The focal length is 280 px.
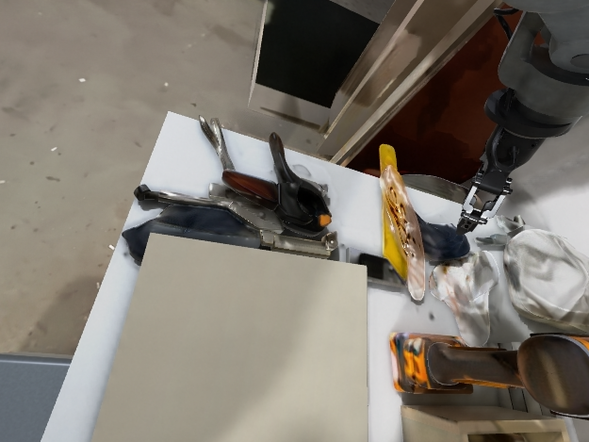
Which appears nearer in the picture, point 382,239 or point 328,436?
point 328,436

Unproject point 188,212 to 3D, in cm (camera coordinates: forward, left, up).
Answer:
(35.7, 13.6, 1.1)

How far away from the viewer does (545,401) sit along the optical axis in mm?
224

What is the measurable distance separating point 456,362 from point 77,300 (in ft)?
3.918

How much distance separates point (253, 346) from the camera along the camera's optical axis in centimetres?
31.6

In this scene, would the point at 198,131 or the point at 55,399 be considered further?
the point at 55,399

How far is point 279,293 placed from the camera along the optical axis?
344 millimetres

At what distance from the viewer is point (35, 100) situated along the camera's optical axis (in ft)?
3.987

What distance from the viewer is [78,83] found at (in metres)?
1.317

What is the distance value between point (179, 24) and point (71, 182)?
1197 mm

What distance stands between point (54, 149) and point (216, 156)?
1185 millimetres

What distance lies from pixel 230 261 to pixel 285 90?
1421 mm

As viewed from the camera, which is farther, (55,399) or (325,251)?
(55,399)

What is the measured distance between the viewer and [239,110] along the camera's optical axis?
1.611 m

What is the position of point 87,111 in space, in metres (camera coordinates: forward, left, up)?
(1.281, 0.954, 0.503)

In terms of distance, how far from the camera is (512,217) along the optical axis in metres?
0.957

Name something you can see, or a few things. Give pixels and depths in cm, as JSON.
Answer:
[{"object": "orange power drill", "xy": [563, 368], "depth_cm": 21.7}, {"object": "crumpled white sheet", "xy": [455, 277], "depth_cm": 49.2}, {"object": "silver locking pliers", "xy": [269, 219], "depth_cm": 38.9}]

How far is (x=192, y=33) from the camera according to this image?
170.3 centimetres
